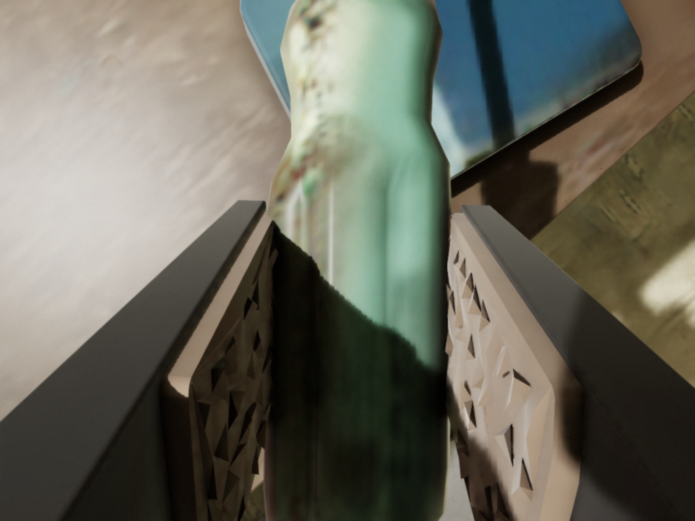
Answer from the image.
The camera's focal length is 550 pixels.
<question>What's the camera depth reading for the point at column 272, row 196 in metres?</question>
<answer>0.073</answer>
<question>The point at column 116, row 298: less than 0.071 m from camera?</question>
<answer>No.</answer>
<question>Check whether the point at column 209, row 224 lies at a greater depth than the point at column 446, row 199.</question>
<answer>Yes.</answer>
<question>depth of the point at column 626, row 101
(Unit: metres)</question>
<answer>0.168</answer>
